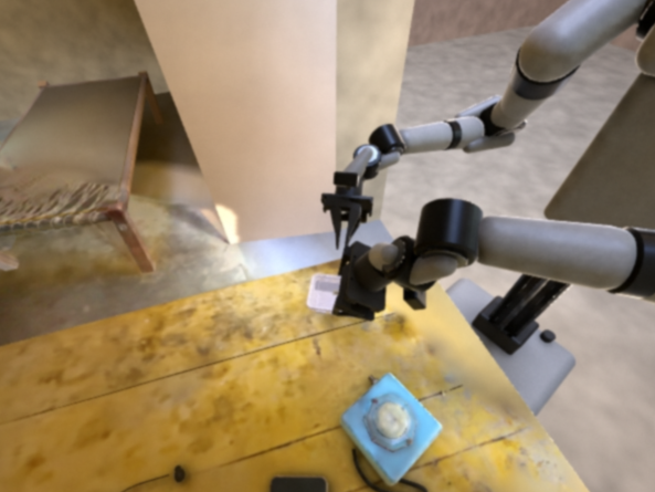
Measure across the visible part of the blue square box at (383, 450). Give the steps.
True size ≈ 12.5 cm
Edge pixels: (359, 475), (425, 409)
Size in pixels = √((425 - 359)² + (475 - 409)²) = 93 px
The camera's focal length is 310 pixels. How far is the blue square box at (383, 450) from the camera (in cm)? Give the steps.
Depth = focal length × true size / size in pixels = 310 × 12.5 / 93 = 41.7 cm
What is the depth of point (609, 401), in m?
1.136
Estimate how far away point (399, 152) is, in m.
0.638
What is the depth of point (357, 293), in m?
0.443
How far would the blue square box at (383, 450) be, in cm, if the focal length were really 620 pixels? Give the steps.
Depth = focal length × true size / size in pixels = 620 × 12.5 / 93 = 83.3 cm
